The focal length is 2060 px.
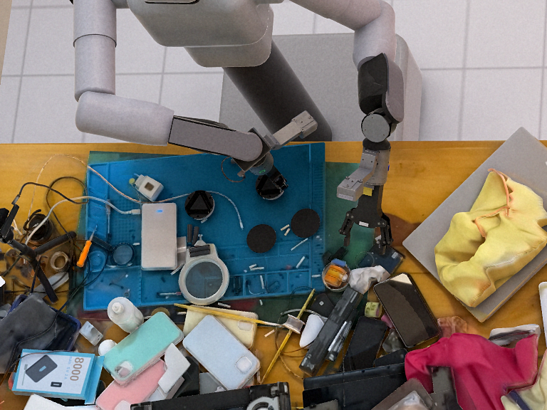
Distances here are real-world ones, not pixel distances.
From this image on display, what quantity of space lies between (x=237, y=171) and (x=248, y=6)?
0.48m

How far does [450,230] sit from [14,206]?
0.91 metres

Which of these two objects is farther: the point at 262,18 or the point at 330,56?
the point at 330,56

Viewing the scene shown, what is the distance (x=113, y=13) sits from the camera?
4.27 meters

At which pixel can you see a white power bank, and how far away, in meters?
(164,234), 4.519 meters

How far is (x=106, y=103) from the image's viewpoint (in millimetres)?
4163

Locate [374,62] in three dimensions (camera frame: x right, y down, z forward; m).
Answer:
(0.210, -0.297, 4.291)

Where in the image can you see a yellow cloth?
(508, 230)

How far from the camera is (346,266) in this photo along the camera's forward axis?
14.440 feet

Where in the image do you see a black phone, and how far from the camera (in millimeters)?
(407, 325), 4311 millimeters

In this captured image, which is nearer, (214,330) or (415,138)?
(214,330)

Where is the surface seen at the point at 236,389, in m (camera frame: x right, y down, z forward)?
(-0.077, 0.386, 4.312)

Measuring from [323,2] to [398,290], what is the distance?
2.063ft

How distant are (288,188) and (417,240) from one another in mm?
325

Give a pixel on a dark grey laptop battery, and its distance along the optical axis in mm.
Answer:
(326, 349), 4327 mm

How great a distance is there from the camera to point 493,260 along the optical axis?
4.20 meters

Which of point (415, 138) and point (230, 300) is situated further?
point (415, 138)

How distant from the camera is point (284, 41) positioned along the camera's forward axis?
5.22 metres

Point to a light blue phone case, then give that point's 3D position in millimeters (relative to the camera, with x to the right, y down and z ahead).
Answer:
(216, 354), at (-121, 318, 4397)

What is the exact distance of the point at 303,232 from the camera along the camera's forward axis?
4456 mm

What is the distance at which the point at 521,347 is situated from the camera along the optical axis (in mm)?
4147

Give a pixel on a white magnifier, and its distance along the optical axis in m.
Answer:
(206, 271), 4.473 m

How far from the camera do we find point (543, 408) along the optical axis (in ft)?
13.55
